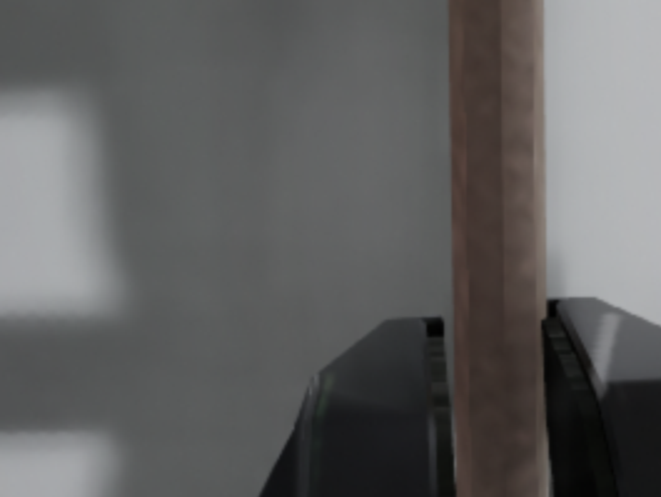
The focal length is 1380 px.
| nearest to cam (the spot at <520, 408>|the spot at <86, 46>) | The spot at <520, 408> |
| the spot at <355, 183> camera depth | 16.9 cm |
| distance the spot at <86, 46> to the spot at <355, 183> | 3.5 cm |
| the spot at <569, 218> z distance from camera | 16.9 cm |
| the spot at <198, 176> camera range | 16.9 cm |
